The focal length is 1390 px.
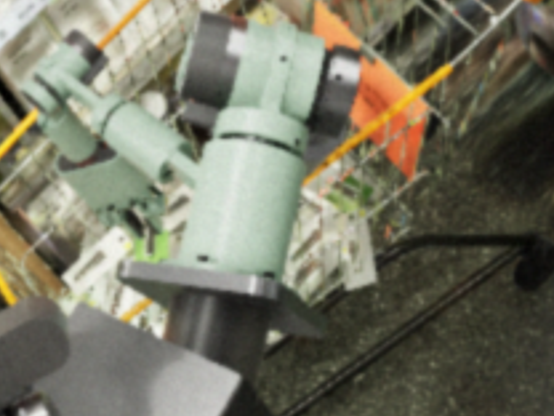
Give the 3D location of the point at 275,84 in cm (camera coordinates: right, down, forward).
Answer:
(-0.1, -10.8, 122.2)

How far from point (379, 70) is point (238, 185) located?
87.3 cm

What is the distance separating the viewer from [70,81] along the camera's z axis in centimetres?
171.4

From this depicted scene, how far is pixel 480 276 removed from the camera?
2.384 metres

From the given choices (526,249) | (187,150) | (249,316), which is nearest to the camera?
(249,316)

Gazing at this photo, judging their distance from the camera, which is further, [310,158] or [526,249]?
[526,249]

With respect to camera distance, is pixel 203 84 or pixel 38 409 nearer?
pixel 38 409

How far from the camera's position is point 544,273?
249.2cm

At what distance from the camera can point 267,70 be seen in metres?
1.224

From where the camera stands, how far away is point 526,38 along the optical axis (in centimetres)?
272.0

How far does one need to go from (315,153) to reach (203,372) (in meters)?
0.375

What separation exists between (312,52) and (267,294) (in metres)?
0.237

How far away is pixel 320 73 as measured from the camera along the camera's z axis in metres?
1.269

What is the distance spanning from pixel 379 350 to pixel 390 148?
1.408 feet

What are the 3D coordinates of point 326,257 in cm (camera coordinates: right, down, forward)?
(7.4, 7.4, 211.3)

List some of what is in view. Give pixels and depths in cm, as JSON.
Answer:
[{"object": "wire shopping cart", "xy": [382, 86], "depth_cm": 204.4}]

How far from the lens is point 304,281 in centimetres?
203.3

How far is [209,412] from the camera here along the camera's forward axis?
1063mm
